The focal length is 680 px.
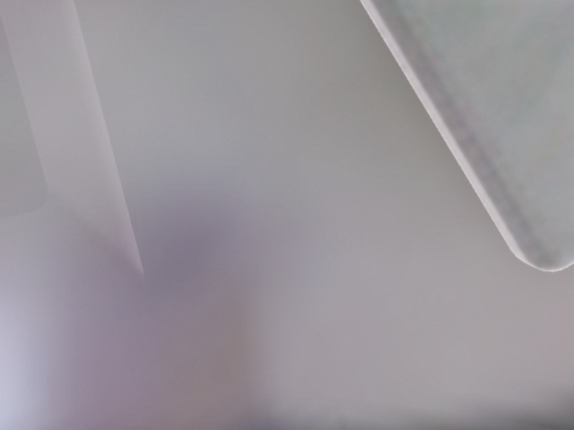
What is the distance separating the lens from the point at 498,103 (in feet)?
0.625

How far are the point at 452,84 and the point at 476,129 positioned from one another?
1.4 cm

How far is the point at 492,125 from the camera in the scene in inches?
7.52

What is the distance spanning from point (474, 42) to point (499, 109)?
0.065 feet

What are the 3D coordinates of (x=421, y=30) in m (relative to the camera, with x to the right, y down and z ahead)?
(0.037, -0.051, 0.188)

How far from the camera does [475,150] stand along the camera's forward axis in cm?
19.5

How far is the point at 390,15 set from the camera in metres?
0.191

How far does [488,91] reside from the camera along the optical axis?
19.0 centimetres

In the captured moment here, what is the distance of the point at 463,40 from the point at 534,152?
3.7 cm

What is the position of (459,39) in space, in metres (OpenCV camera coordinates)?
(0.048, -0.048, 0.188)

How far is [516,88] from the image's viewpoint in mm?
190

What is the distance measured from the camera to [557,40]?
189 mm

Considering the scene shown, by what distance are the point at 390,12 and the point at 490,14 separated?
0.089 feet

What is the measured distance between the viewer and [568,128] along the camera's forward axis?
19.2 centimetres

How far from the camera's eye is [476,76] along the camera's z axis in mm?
189

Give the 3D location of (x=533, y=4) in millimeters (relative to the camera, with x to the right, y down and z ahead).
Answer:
(68, -58, 187)
